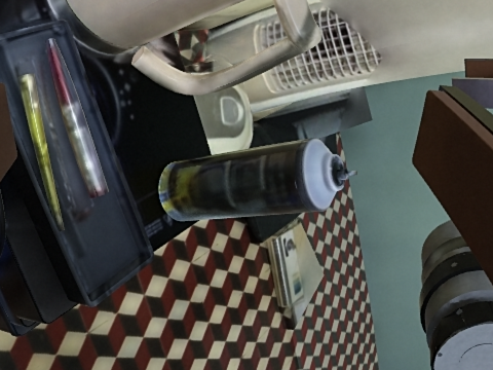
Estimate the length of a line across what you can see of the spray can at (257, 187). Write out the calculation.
True size ≈ 6.7 cm
Endpoints: (255, 148), (260, 215)
Size in the image = √((260 − 255)² + (215 − 148)²) = 67 px
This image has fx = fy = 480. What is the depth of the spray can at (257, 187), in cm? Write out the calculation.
Distance from the camera = focal length × true size ÷ size in the image = 480 × 6.7 ÷ 67 = 48.0 cm
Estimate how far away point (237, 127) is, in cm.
134.7
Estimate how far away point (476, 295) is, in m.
0.303
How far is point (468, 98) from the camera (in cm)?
7.2
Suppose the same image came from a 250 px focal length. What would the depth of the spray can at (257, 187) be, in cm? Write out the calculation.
Distance from the camera = focal length × true size ÷ size in the image = 250 × 6.7 ÷ 67 = 25.0 cm
